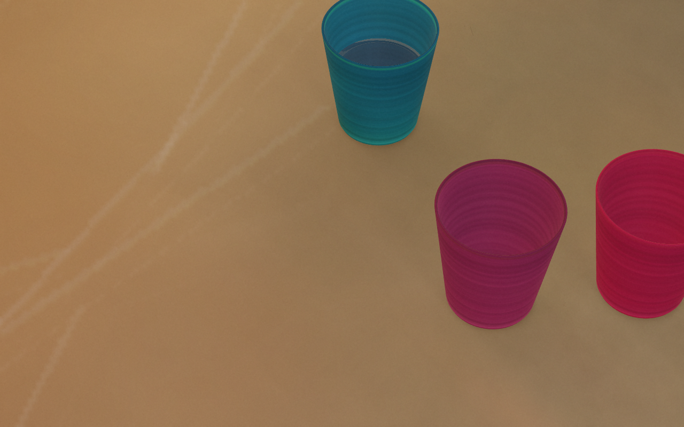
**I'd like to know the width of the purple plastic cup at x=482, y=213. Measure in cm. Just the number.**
7.1

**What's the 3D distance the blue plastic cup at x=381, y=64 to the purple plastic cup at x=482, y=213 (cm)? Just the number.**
14.3

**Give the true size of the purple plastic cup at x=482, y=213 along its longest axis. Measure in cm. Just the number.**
10.0

